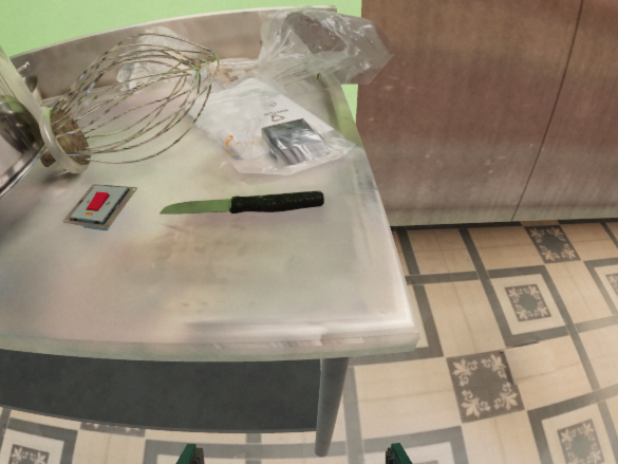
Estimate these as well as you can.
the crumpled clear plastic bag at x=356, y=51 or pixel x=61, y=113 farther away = crumpled clear plastic bag at x=356, y=51
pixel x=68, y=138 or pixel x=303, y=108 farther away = pixel x=303, y=108
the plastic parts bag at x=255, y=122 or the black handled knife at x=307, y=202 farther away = plastic parts bag
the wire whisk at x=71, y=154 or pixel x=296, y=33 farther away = pixel x=296, y=33
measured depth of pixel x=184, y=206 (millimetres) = 478
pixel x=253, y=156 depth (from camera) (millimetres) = 562
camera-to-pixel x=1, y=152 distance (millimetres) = 449
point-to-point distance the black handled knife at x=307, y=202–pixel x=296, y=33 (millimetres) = 429
